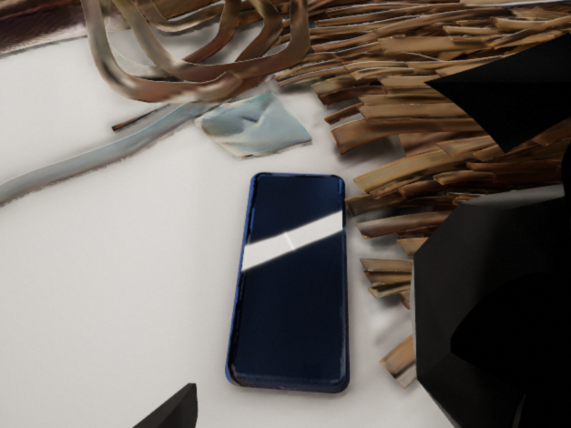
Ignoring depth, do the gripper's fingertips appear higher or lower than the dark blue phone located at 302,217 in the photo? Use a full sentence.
In the photo, the gripper's fingertips appear lower than the dark blue phone located at 302,217.
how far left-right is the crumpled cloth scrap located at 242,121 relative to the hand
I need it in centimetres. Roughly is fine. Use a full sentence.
In the left-right direction, the crumpled cloth scrap located at 242,121 is displaced from the claw by 6 cm left.
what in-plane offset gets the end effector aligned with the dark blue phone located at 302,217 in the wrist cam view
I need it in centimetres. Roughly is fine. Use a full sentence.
To face the dark blue phone located at 302,217 head-on, the hand should translate 0 cm left and 3 cm up.
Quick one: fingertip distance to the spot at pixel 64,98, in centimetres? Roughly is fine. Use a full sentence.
Distance from the claw tips to the spot at pixel 64,98 is estimated at 40 cm.
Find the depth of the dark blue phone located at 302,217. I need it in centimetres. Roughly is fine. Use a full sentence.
Relative to the camera, the dark blue phone located at 302,217 sits at a depth of 26 cm.
